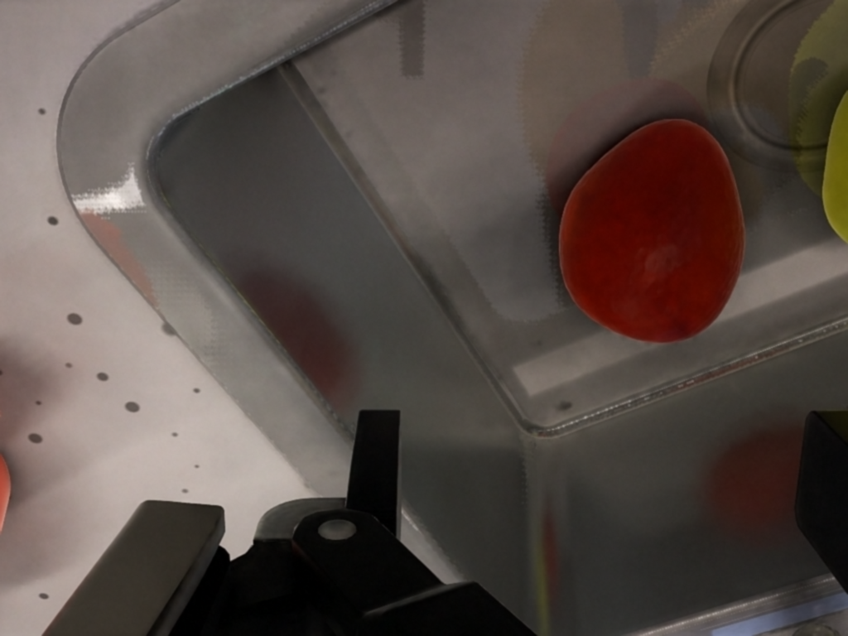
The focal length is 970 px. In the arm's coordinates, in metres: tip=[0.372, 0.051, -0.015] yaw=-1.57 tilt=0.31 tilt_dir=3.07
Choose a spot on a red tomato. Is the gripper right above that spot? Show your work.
Red tomato: pixel (671, 249)
Going straight down, the gripper lands at: (550, 198)
Error right in the image ≈ 0.021 m
Error up in the image ≈ 0.008 m, ignoring height (the point only appears below the landing spot because of the viewpoint)
Image right, in the arm's axes = (cos(yaw), sin(yaw)) = (cos(-1.57), sin(-1.57)) = (0.001, -1.000)
Image up, in the arm's axes = (-sin(yaw), cos(yaw)) = (1.000, 0.001)
Move = error right * image right + error up * image up = 0.021 * (0.001, -1.000) + 0.008 * (1.000, 0.001) = (0.008, -0.021) m
Target = tip + move = (0.372, 0.051) + (0.008, -0.021) = (0.380, 0.030) m
Distance to move = sqrt(0.008^2 + (-0.021)^2) = 0.022 m
Lined up (within 0.02 m)? 0.022 >= 0.02, so no
